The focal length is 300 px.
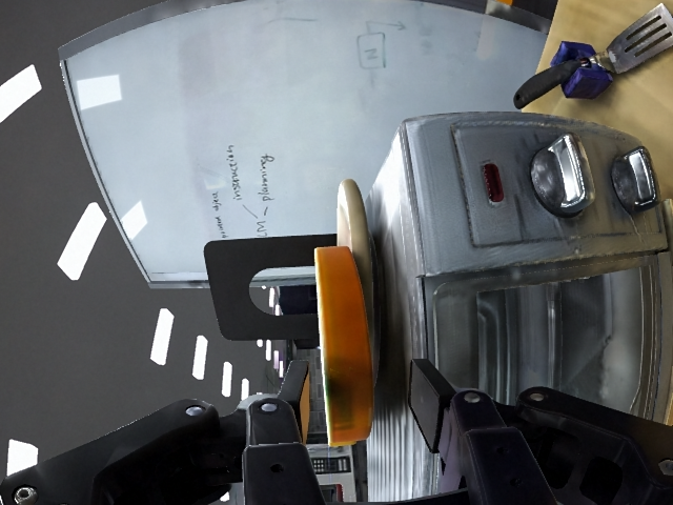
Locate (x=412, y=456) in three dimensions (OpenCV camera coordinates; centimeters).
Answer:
(4.1, 10.9, 13.0)

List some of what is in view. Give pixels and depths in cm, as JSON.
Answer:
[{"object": "spatula", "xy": [575, 69], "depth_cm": 18.3}, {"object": "black stand", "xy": [229, 273], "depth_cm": 28.6}, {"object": "toy bread slice", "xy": [348, 332], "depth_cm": 12.2}]

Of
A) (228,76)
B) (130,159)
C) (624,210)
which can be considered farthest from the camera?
(130,159)

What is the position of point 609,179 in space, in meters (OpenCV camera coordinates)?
(0.150, -0.040, 0.111)

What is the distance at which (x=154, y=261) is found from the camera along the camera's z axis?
1106mm

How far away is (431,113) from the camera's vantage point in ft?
2.576

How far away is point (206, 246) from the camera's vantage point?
0.276 meters

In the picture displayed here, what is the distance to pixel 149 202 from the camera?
0.913 meters

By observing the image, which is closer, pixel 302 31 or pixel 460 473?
pixel 460 473

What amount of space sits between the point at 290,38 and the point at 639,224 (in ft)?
2.616

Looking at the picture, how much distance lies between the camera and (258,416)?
0.203 ft

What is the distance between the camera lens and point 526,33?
1.924 ft

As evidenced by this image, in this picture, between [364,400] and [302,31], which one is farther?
[302,31]

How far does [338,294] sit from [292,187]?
84.7cm

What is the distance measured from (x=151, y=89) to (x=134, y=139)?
18.2cm

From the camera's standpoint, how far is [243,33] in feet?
1.950

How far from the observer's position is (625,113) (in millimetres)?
166

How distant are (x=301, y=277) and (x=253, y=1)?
3.311 feet
